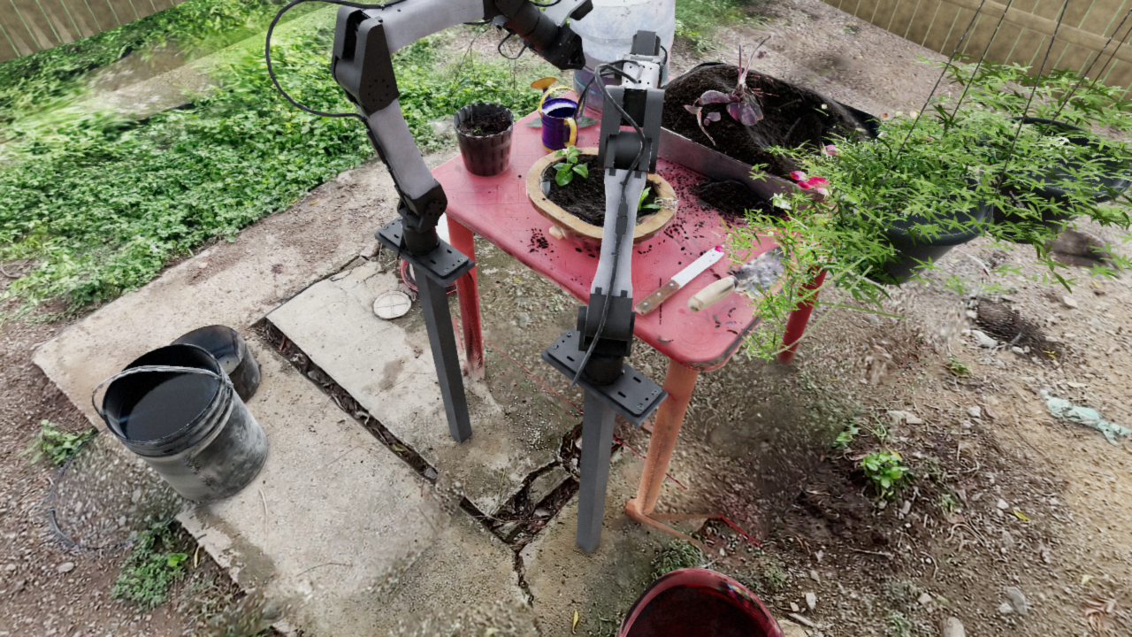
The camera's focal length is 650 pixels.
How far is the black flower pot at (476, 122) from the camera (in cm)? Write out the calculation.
Actual size ≈ 16.3 cm
Opposite edges: (477, 175), (485, 102)
Size in pixels = √((485 − 477)² + (175 − 102)²) = 73 px
Depth = focal length × actual size / size in pixels = 650 × 16.3 / 73 = 145.1 cm
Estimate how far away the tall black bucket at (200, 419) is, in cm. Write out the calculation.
Actual size ≈ 41.5 cm
Opposite edges: (138, 357), (230, 494)
Size in pixels = √((230 − 138)² + (494 − 357)²) = 165 px
Depth = focal length × actual size / size in pixels = 650 × 41.5 / 165 = 163.5 cm
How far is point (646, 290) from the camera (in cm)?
123.5
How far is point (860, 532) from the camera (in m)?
1.659
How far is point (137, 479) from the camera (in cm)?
179.0
